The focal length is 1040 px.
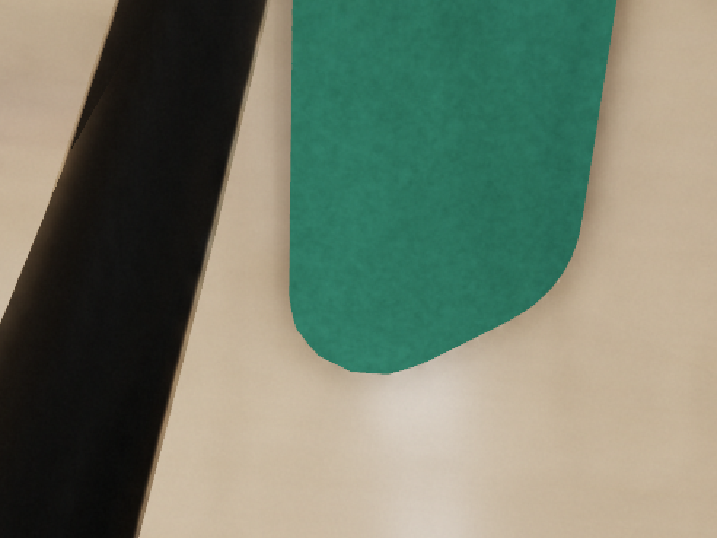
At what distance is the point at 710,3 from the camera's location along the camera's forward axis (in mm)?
213

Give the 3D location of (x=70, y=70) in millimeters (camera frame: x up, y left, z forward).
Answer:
(42, 61, 224)

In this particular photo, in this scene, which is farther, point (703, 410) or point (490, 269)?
point (703, 410)

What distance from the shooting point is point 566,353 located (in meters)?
0.25

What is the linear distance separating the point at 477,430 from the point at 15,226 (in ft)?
0.41

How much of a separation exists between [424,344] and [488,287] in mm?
21

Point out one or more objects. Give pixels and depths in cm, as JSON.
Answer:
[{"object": "green cloth", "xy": [385, 137], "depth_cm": 22.2}]

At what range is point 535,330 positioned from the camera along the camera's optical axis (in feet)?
0.82

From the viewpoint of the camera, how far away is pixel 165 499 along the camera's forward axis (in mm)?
279

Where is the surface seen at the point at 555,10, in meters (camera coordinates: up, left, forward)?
(0.052, -0.040, 0.208)

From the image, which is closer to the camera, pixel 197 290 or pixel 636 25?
pixel 197 290

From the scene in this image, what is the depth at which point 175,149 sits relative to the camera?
28 mm

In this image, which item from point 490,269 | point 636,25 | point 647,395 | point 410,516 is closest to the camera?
point 636,25

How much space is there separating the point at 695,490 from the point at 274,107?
0.493ft

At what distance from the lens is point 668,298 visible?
0.25 metres

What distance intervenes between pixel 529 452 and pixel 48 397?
25.5 centimetres

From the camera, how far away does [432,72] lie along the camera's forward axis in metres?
0.21

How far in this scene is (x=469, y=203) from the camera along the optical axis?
0.750 ft
